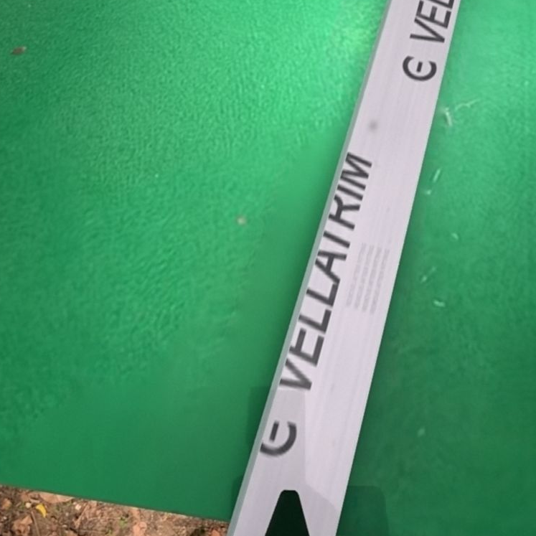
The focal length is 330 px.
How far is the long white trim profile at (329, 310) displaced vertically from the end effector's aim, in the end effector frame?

up by 3.6 centimetres

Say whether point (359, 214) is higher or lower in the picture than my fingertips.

higher

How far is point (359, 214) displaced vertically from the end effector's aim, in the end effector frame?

up by 7.3 centimetres

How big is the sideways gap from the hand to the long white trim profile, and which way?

right by 1.6 centimetres

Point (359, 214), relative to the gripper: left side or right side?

right

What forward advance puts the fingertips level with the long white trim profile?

6.1 centimetres

